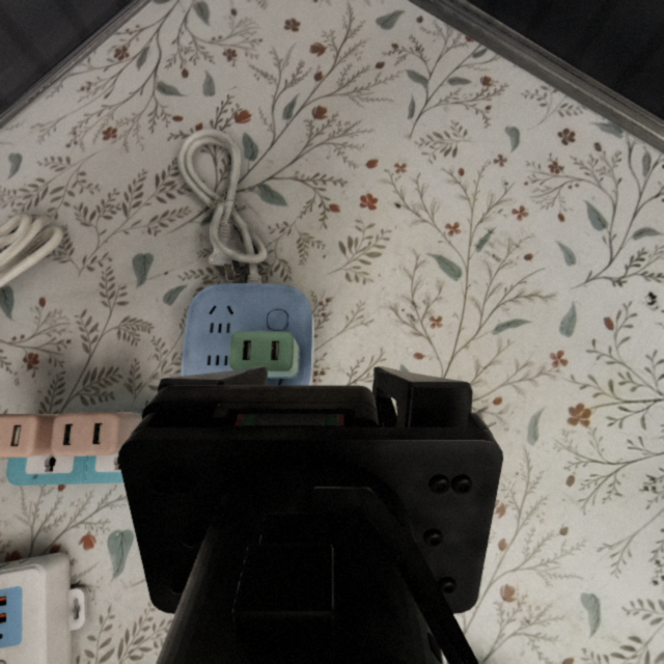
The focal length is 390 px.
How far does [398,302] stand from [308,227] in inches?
4.15

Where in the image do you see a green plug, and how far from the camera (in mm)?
(257, 343), 247 mm

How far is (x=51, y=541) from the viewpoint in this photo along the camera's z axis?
0.29 metres

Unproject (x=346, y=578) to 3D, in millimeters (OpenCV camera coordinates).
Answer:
(3, 44, 70)

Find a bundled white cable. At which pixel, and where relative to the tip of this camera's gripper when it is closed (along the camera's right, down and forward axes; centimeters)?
[12, 257], offset (-26.7, -8.8, 12.7)

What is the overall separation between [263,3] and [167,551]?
0.50 meters

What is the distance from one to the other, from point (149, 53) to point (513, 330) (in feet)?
1.45

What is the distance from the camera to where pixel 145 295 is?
0.34 m

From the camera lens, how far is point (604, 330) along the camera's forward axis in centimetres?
32.3

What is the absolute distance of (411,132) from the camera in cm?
36.8

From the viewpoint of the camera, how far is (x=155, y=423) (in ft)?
0.36

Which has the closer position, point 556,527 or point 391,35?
point 556,527

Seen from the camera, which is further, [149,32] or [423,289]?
[149,32]

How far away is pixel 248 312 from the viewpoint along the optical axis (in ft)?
0.98

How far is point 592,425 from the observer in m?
0.31

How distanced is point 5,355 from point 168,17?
1.213ft

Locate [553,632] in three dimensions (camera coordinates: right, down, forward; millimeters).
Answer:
(158, 214, 276)

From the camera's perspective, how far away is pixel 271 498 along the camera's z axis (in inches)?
3.45

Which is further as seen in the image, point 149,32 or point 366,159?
point 149,32
